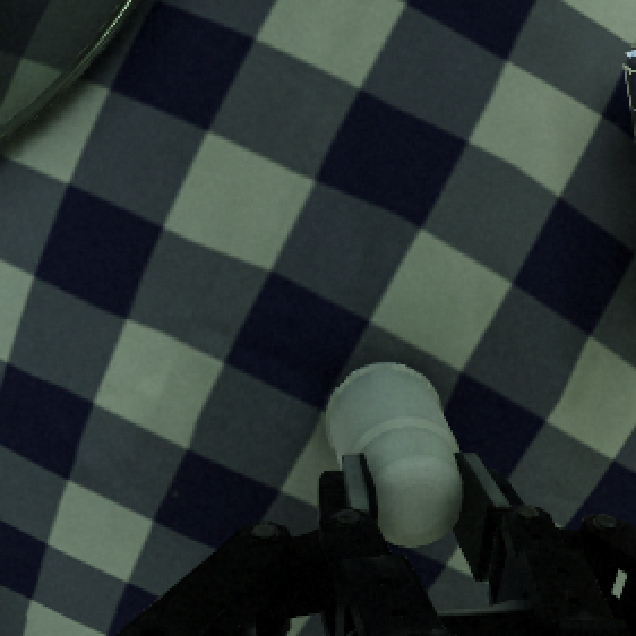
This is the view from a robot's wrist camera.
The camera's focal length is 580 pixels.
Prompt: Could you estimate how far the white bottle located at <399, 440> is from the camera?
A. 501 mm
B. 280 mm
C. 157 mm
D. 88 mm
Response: C. 157 mm

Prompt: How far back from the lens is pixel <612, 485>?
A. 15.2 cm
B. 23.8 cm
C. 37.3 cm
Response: B. 23.8 cm

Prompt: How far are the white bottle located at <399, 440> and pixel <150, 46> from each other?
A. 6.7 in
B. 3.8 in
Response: A. 6.7 in

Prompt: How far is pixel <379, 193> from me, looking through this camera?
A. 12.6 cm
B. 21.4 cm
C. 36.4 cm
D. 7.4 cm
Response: B. 21.4 cm

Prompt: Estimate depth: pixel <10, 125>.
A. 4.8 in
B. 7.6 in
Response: B. 7.6 in

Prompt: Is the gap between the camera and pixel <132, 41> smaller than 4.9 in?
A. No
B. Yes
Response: A. No

